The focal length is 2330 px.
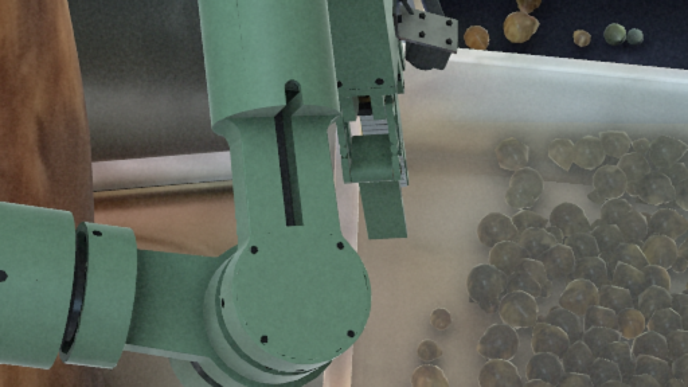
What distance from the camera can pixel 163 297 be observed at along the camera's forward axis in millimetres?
1130

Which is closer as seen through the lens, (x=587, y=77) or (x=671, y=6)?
(x=587, y=77)

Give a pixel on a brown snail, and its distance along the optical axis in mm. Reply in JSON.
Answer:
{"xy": [524, 27], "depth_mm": 1812}

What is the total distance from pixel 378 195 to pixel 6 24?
0.82 m

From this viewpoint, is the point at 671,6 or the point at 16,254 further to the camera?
the point at 671,6

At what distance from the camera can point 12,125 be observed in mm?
2148

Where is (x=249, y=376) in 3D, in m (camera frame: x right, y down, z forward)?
(-0.046, 0.089, 1.130)

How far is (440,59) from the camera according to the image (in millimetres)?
1313

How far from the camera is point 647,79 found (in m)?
1.66

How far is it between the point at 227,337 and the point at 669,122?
0.65 meters

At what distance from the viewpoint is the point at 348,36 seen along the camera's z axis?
49.54 inches

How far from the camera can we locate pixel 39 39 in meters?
2.18

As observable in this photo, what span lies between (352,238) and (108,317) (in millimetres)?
402

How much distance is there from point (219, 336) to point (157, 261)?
50 mm

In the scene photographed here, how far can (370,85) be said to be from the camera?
1.28 metres

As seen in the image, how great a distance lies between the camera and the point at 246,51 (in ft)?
3.61

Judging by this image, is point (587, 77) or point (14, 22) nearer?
point (587, 77)

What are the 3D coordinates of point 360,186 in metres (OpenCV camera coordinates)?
(0.010, -0.004, 1.364)
